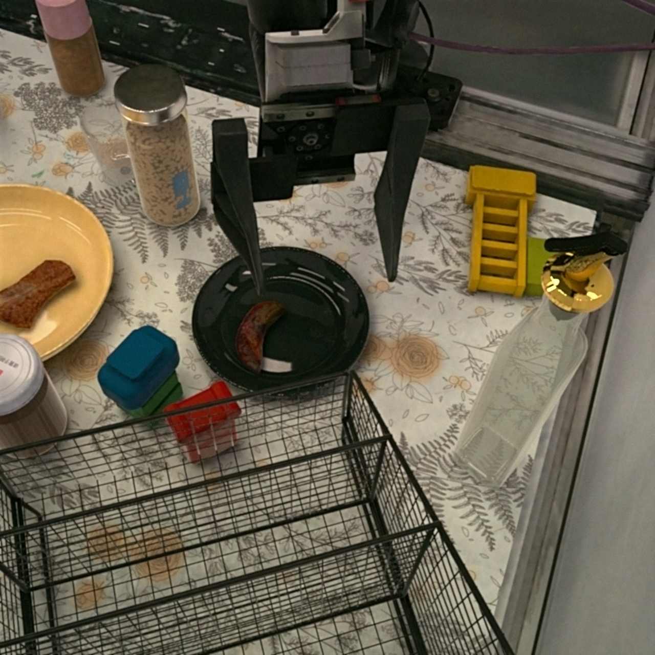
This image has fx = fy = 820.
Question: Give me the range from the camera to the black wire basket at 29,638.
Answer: 40.1 centimeters

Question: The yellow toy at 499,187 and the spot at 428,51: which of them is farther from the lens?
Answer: the spot at 428,51

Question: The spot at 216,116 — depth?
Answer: 86.0 centimeters

